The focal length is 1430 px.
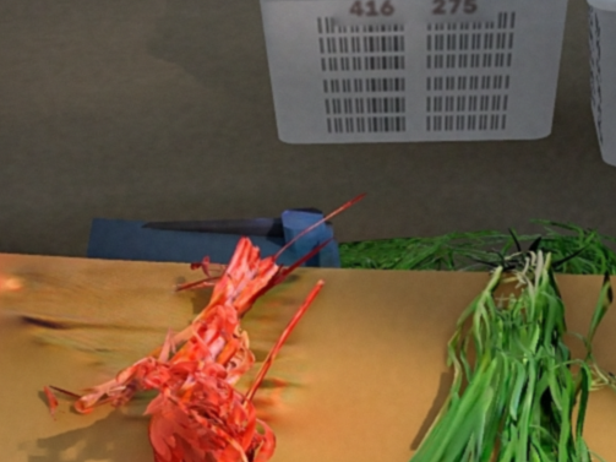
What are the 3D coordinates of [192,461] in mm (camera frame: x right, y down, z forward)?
(-80, 160, 991)

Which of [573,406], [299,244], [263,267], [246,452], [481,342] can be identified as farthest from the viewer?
[299,244]

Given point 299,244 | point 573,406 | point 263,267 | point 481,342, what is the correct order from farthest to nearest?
point 299,244 > point 263,267 > point 481,342 > point 573,406

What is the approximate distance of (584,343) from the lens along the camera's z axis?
1.091 meters

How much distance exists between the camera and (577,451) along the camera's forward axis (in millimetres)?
960

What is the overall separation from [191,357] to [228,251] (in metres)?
0.691

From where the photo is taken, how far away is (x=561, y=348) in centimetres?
111.3

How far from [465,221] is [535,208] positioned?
14.3 centimetres

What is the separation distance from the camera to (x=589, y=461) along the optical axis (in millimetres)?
954

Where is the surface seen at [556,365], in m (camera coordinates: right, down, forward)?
(0.179, 0.097, 1.039)

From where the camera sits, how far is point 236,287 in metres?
1.174

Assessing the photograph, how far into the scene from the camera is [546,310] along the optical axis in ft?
3.665

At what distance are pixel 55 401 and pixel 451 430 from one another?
0.983ft

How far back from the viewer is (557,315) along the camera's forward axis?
113.7cm

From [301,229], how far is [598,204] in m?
1.161

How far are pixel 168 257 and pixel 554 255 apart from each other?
0.673 m

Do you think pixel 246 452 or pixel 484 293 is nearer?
pixel 246 452

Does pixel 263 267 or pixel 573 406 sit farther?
pixel 263 267

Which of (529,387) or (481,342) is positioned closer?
(529,387)

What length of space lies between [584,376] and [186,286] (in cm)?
36.6

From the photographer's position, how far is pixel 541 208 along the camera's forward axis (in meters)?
2.736

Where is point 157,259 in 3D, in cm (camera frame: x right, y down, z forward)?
(-18.2, 3.4, 171.8)

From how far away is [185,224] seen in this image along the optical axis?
1781 millimetres
